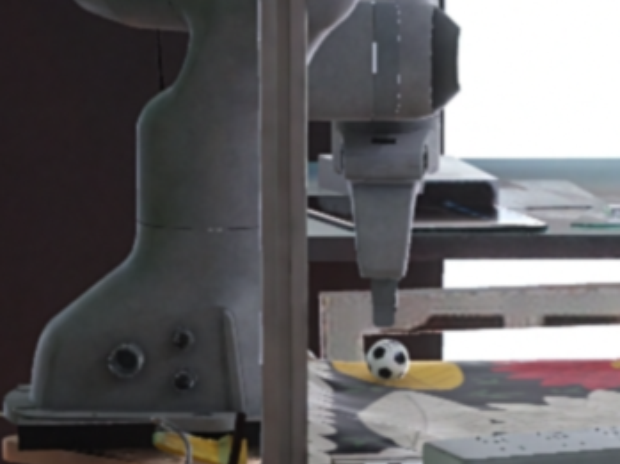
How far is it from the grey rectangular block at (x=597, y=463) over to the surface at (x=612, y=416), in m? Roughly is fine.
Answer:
0.7 m.
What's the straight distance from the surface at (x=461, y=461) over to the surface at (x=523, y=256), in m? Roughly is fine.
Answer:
1.6 m.
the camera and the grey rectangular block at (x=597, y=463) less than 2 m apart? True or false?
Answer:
False.
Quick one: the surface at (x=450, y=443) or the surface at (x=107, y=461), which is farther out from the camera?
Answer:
The surface at (x=107, y=461).
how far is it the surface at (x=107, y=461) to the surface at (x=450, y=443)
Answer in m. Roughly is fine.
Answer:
0.5 m.
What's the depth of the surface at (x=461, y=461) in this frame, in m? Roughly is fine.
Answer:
2.5 m.
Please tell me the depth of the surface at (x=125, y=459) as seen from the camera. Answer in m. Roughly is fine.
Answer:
3.0 m.
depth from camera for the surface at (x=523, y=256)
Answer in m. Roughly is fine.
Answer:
4.1 m.
